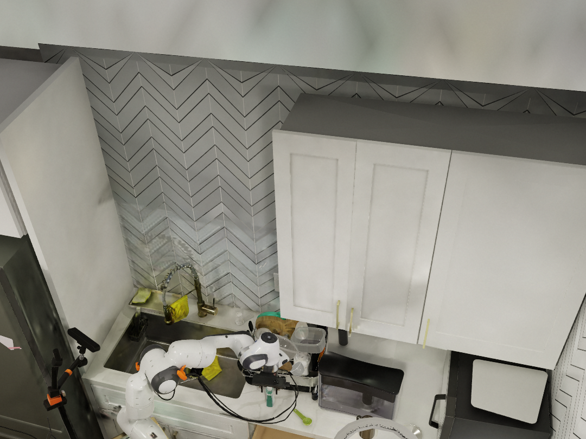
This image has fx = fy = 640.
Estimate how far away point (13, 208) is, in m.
2.440
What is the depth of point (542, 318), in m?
2.361
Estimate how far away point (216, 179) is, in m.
2.820
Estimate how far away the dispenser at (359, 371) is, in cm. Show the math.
Physical size: about 35.3 cm
Edge pixels: (319, 361), (401, 383)
Size in pixels = sqrt((401 - 319)^2 + (383 - 361)^2) = 85 px
Distance = focal length * physical size / size in pixels = 640 * 35.3 / 85 = 265.8 cm
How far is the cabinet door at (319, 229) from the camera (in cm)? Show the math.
Physical size: about 28.7 cm
Edge pixels: (276, 227), (350, 232)
Size in pixels = sqrt((350 - 276)^2 + (232 - 227)^2) = 74 px
Distance = focal length * physical size / size in pixels = 640 * 28.7 / 74 = 248.2 cm
